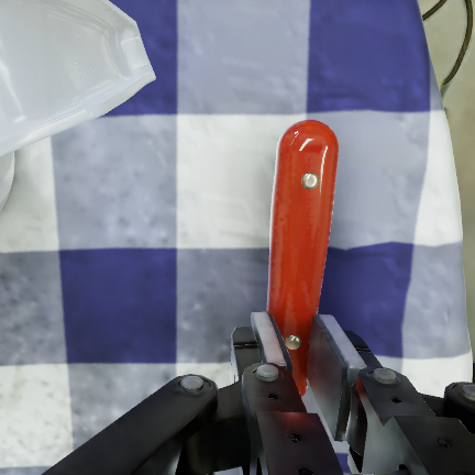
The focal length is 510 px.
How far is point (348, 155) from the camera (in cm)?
16.8
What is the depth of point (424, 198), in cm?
17.1
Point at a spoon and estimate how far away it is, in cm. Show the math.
Position in the image: (313, 165)
Opposite edges: (269, 254), (325, 260)
Size in the image = √((325 − 269)² + (260 − 254)²) = 56 px
Physical size ≈ 1.7 cm
Depth = focal length × physical size / size in the image = 510 × 1.7 / 56 = 15.5 cm
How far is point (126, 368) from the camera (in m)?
0.187
